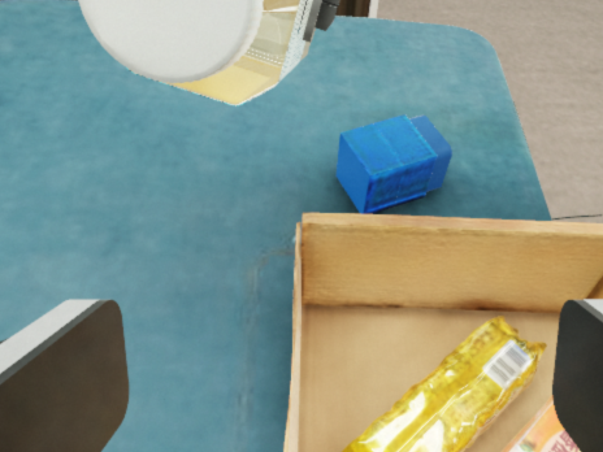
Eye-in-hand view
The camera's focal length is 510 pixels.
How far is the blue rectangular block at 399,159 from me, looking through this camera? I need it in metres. Roughly 0.484 m
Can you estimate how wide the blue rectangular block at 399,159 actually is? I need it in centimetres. Roughly 11.9 cm
